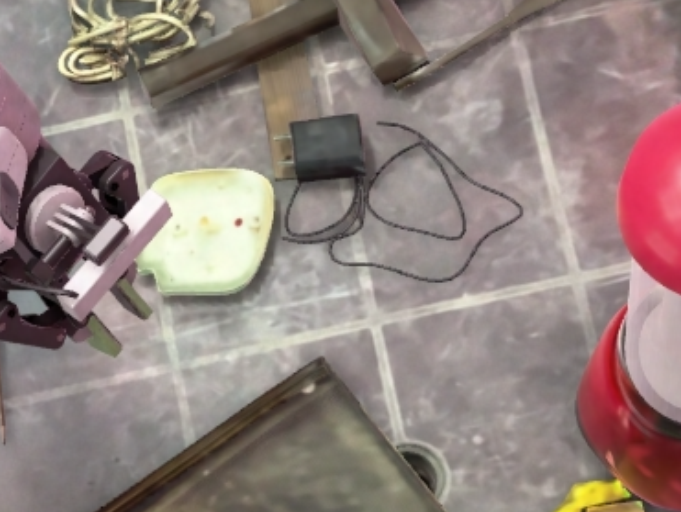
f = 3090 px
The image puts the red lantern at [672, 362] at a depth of 6 feet.
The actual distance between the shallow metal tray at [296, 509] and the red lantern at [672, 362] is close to 1 foot.
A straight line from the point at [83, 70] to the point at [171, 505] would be 1 foot long.
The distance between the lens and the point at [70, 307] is 6 feet.
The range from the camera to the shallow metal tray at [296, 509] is 7 feet.
